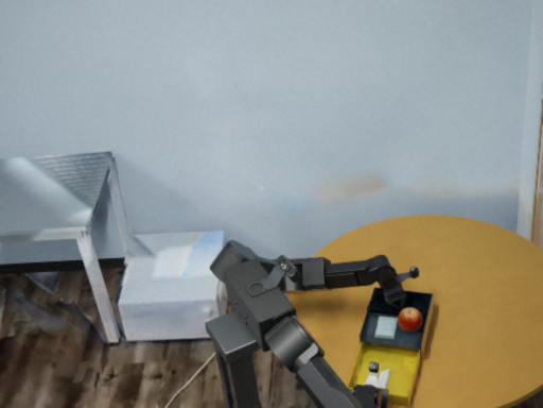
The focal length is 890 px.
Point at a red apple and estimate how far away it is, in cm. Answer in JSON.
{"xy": [406, 321], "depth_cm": 293.3}
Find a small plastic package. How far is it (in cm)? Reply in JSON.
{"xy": [390, 324], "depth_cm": 299.7}
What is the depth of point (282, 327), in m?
2.431
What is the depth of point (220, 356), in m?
2.677
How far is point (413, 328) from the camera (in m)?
2.943
